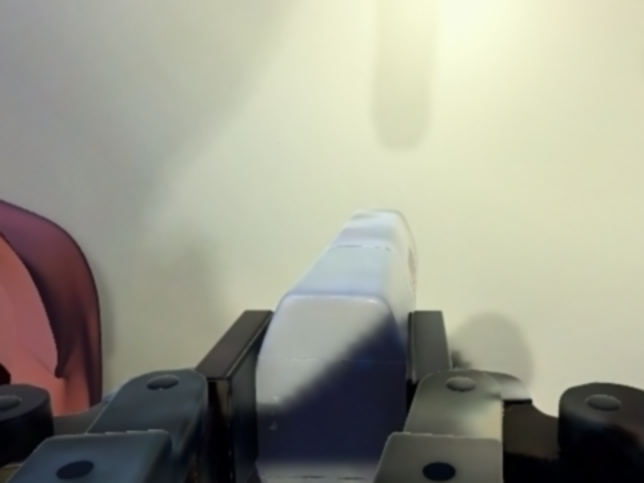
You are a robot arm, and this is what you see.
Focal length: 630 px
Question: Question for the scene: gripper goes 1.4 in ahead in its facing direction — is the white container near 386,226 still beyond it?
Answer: yes

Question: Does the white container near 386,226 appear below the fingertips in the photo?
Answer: no

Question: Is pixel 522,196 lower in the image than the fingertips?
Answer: no

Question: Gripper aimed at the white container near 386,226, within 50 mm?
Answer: yes

